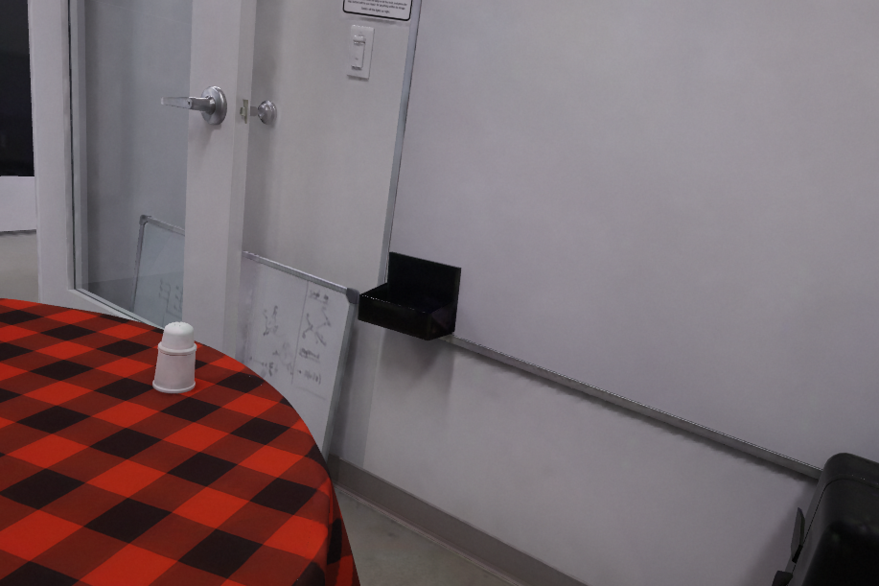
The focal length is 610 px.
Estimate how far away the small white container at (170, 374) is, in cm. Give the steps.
Actual size: about 7.7 cm
Opposite edges: (173, 393), (175, 322)
Apparent size = sqrt((175 - 173)^2 + (393 - 322)^2) = 71 px
Distance = focal length * actual size / apparent size = 610 * 7.7 / 71 = 66.2 cm
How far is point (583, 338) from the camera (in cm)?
131.5
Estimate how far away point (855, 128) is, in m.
1.018
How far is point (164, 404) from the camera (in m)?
0.629
